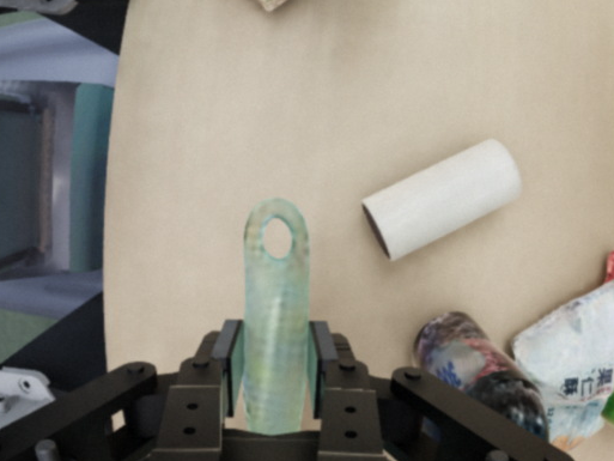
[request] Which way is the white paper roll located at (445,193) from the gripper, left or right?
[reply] right
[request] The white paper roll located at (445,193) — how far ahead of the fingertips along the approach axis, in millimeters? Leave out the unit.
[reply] 89
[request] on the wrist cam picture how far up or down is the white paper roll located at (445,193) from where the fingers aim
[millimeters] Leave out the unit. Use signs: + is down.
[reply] -58
